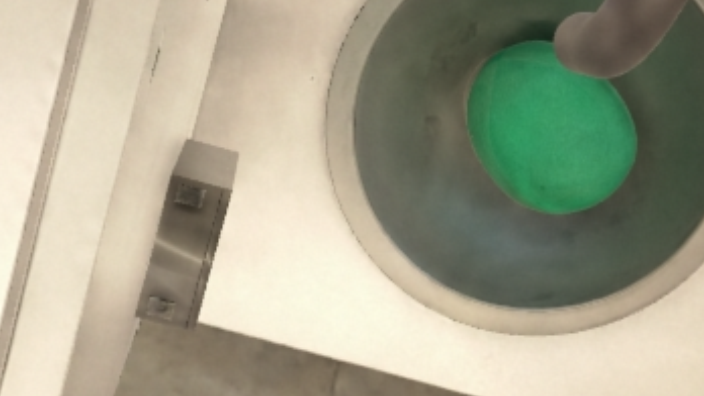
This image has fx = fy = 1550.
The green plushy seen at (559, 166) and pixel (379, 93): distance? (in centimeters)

7.8

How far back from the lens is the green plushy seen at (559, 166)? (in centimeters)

60.2

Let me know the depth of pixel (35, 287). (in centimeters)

21.0

